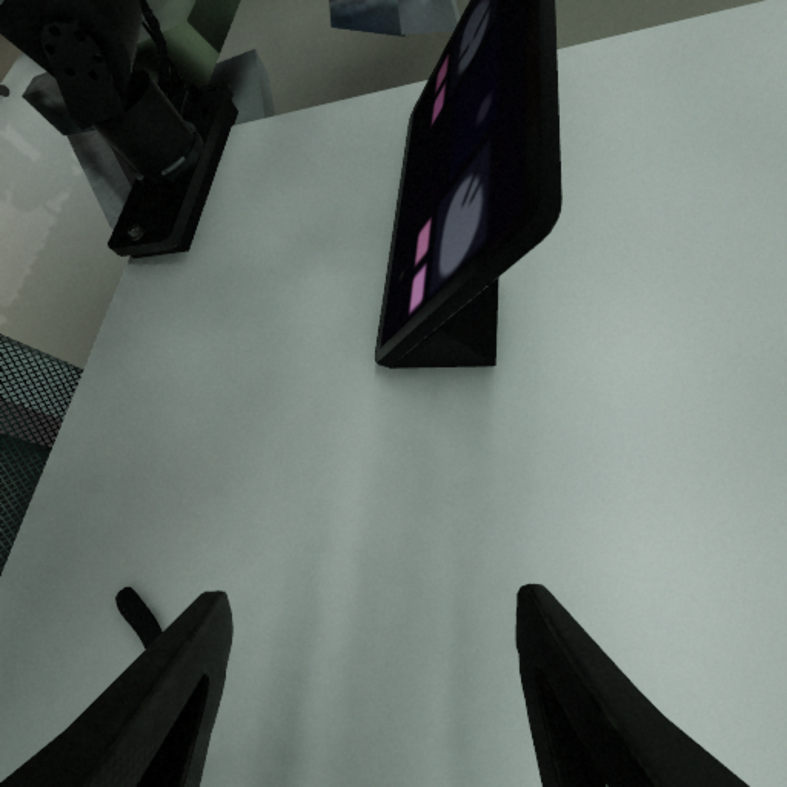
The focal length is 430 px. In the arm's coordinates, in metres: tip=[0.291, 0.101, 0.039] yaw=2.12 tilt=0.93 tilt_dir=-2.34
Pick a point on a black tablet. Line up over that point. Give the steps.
Black tablet: pixel (458, 166)
Going straight down, the gripper lands at: (459, 587)
Offset right in the image ≈ 0.024 m
Offset up in the image ≈ 0.196 m
Image right, in the arm's axes = (cos(yaw), sin(yaw)) = (cos(2.12), sin(2.12)) = (-0.522, 0.853)
Image up, in the arm's axes = (-sin(yaw), cos(yaw)) = (-0.853, -0.522)
Move = offset right · image right + offset up · image up = 0.024 · (-0.522, 0.853) + 0.196 · (-0.853, -0.522) = (-0.180, -0.082) m
Goal = tip + move = (0.291, 0.101) + (-0.180, -0.082) = (0.111, 0.019) m
Distance to move = √((-0.180)² + (-0.082)²) = 0.198 m
Lined up before the move (within 0.02 m)? 0.198 ≥ 0.02, so no
